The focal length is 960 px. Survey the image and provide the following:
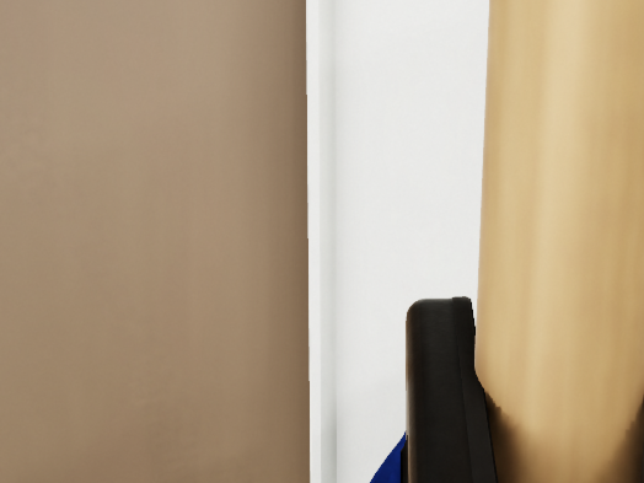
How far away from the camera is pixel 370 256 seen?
21.1 cm

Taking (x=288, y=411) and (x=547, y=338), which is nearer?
(x=547, y=338)

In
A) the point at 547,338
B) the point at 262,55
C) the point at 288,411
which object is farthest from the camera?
the point at 288,411

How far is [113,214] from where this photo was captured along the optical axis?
9.37 inches

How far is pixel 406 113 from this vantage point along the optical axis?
0.201 metres

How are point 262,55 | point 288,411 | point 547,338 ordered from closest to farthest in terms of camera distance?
point 547,338
point 262,55
point 288,411

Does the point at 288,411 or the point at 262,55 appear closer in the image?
the point at 262,55

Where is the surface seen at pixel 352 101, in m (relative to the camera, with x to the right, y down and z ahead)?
(0.006, -0.030, 0.201)

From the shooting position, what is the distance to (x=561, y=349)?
0.074 metres

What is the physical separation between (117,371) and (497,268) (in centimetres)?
18.9

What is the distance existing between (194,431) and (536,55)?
0.200 meters

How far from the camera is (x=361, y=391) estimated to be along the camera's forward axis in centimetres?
22.0

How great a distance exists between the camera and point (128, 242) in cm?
24.0

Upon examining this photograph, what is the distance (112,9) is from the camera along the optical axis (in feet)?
0.733

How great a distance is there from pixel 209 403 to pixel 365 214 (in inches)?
2.90

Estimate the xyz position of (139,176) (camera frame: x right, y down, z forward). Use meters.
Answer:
(-0.043, -0.016, 0.235)

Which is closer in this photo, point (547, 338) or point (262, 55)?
point (547, 338)

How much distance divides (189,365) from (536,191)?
0.186 metres

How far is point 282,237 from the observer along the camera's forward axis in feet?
0.772

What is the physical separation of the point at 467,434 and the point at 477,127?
0.435 ft

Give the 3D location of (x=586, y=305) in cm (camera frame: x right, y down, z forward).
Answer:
(2.0, 0.5, 7.2)

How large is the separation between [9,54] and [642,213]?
0.623 feet

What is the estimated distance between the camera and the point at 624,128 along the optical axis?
2.70 inches
